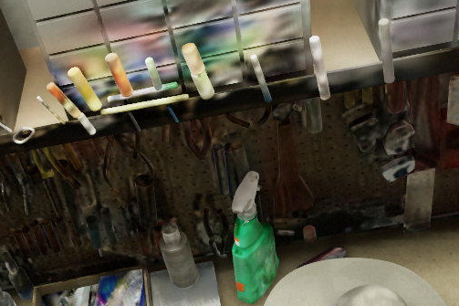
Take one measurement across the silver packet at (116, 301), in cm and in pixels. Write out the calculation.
Physical size ≈ 9.6 cm
Edges: (95, 301), (143, 301)
Size in pixels = 143 - 95 = 48 px
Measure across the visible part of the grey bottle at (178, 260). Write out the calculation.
Physical size ≈ 5.5 cm
Edges: (165, 264), (192, 256)
Size in pixels = √((192 - 165)² + (264 - 256)²) = 28 px
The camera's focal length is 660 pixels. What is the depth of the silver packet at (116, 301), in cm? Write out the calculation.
Depth = focal length · physical size / size in pixels = 660 · 9.6 / 48 = 132.0 cm
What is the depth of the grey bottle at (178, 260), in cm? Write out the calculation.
Depth = focal length · physical size / size in pixels = 660 · 5.5 / 28 = 129.6 cm
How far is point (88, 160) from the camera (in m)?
1.200
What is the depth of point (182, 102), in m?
0.844
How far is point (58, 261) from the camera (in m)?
1.396
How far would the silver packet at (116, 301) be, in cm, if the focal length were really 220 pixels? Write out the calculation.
Depth = focal length · physical size / size in pixels = 220 · 9.6 / 48 = 44.0 cm
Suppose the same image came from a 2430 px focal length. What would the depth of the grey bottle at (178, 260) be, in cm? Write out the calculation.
Depth = focal length · physical size / size in pixels = 2430 · 5.5 / 28 = 477.3 cm
